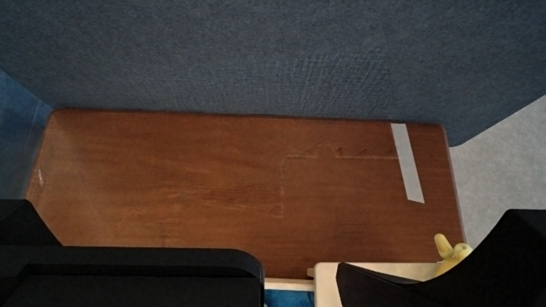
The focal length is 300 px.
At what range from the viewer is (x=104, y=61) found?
354mm

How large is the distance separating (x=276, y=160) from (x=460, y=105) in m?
0.269

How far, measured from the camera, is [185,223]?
0.398 metres

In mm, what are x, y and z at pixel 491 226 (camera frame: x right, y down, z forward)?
(777, 259, 1084)

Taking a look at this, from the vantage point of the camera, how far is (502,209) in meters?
1.106

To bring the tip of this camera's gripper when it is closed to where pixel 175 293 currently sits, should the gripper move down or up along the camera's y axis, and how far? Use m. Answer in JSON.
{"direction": "up", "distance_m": 0.042}

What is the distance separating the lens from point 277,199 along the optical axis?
41.4 centimetres

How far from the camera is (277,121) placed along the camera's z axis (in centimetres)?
45.4

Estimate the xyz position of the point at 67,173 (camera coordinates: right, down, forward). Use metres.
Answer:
(-0.279, 0.027, 0.414)

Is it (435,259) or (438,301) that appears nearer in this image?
(438,301)

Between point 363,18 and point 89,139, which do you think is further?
point 89,139

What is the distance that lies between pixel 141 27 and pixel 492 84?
41.0 centimetres

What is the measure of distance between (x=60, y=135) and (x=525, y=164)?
147.3cm

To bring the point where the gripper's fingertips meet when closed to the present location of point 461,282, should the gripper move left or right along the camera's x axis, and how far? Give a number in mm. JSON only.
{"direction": "right", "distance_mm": 44}

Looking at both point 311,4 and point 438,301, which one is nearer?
point 438,301

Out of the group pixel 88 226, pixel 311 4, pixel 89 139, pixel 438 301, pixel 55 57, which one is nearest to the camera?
pixel 438 301

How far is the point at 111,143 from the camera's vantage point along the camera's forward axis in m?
0.432

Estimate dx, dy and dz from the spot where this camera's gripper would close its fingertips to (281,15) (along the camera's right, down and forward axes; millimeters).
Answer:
(11, -187, 126)

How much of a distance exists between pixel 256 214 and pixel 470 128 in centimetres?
37.7

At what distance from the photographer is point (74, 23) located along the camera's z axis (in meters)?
0.298

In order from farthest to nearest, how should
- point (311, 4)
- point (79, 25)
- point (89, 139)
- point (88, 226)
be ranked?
point (89, 139) > point (88, 226) > point (79, 25) > point (311, 4)

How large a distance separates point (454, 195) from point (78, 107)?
566 mm

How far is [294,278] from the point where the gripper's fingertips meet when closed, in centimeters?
24.7

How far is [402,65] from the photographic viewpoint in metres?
0.348

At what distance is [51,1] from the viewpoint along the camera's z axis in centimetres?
27.3

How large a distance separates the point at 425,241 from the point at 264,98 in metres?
0.288

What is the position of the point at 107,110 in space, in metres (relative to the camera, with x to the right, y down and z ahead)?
(-0.244, -0.064, 0.451)
